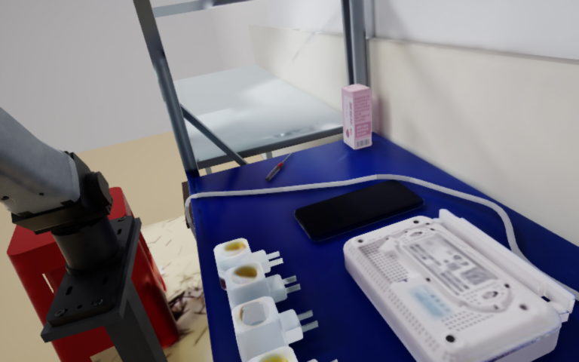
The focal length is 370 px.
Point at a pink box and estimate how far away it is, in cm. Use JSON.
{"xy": [352, 122], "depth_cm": 70.9}
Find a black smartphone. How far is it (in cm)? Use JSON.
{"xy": [350, 211], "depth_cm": 51.3}
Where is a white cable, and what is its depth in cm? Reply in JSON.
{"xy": [501, 214], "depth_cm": 44.5}
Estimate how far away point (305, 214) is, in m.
0.524
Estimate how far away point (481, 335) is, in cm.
28.3
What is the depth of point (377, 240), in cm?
40.4
